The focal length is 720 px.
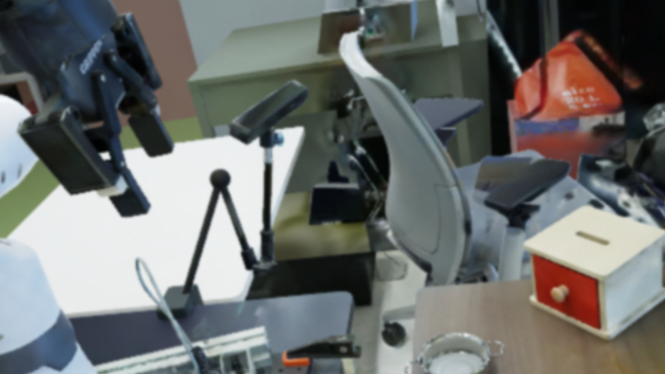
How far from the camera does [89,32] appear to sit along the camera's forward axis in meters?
0.440

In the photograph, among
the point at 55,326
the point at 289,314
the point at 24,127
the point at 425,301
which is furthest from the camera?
the point at 425,301

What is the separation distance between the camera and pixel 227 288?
4.306 feet

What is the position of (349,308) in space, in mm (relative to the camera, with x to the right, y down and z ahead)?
(26, 183, 1088)

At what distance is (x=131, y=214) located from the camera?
1.670 feet

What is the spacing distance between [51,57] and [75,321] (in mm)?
868

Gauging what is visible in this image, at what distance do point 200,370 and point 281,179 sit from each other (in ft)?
2.729

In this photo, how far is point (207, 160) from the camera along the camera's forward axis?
190.7 centimetres

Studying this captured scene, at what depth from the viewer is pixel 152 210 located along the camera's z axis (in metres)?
1.679

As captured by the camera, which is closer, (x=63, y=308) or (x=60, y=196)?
(x=63, y=308)

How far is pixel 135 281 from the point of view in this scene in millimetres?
1397

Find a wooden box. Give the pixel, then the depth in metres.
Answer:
[585,250], 1.043 metres

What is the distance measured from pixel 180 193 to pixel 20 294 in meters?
0.966

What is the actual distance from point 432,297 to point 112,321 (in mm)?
527

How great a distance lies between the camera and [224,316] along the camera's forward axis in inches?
44.69

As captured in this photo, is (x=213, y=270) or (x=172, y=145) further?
(x=213, y=270)

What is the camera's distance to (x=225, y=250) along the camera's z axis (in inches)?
56.71

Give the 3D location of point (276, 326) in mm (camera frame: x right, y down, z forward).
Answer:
(-84, 210, 1082)
